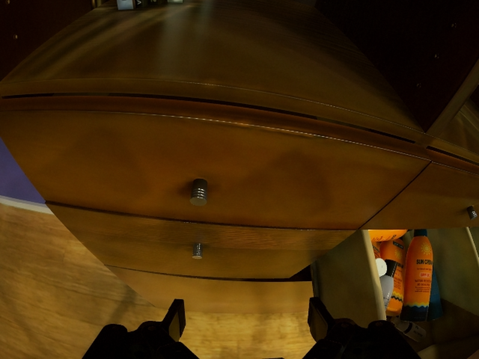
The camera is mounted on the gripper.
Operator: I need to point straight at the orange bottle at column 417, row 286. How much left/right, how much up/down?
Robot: You'd go 32.1 cm right and 9.8 cm down.
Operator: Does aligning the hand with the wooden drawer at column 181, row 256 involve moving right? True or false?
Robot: False.
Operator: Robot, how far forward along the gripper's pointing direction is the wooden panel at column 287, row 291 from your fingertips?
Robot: 36.3 cm forward.
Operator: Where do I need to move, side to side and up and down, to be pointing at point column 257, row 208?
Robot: Roughly 1.0 cm right and 7.0 cm up.
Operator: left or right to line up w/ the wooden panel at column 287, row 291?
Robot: Looks like right.
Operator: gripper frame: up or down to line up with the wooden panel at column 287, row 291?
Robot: Move the gripper down.
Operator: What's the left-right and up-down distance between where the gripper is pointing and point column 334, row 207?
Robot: Shift 8.0 cm right and 6.9 cm up.
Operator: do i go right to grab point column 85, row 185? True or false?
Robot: False.
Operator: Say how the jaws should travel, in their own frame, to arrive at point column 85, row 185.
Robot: Move 13.6 cm left, 8.8 cm up and 1.3 cm forward.
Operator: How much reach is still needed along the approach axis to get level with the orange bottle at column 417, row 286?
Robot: About 17.3 cm along the axis.
